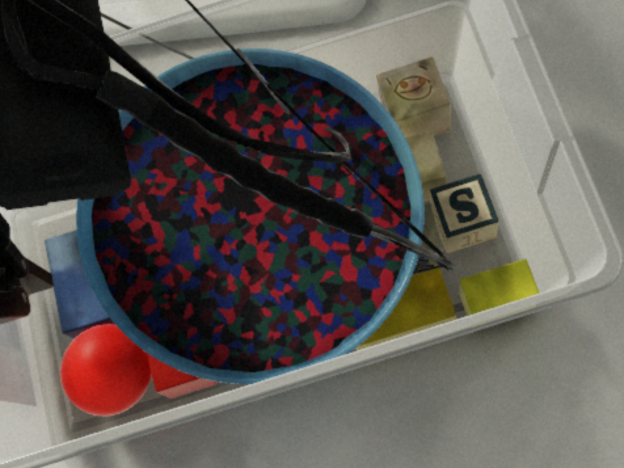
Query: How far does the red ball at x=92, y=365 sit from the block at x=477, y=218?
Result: 22cm
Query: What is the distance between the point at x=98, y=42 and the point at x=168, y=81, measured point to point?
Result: 20cm
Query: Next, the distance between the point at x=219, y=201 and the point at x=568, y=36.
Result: 24cm
